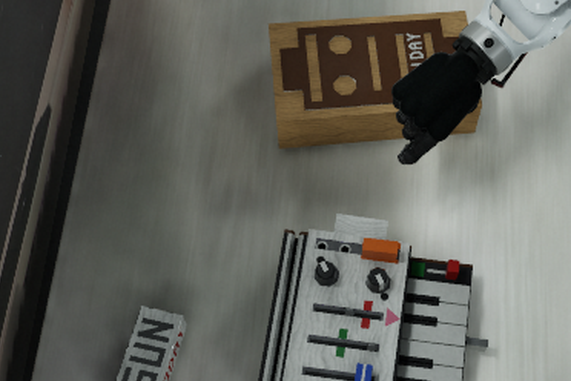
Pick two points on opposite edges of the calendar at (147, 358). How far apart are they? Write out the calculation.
Actual span ≈ 5.9 cm
Opposite edges: (126, 351), (173, 367)
Span in pixels = sqrt((173 - 126)^2 + (367 - 351)^2) = 50 px
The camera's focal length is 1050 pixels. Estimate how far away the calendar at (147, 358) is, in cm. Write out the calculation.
Distance = focal length * actual span / span in pixels = 1050 * 5.9 / 50 = 123.9 cm
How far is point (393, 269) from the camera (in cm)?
125.7
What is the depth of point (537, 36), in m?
1.21
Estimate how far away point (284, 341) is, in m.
1.21
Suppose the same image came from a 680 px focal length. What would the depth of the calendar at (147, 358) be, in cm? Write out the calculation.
Distance = focal length * actual span / span in pixels = 680 * 5.9 / 50 = 80.2 cm
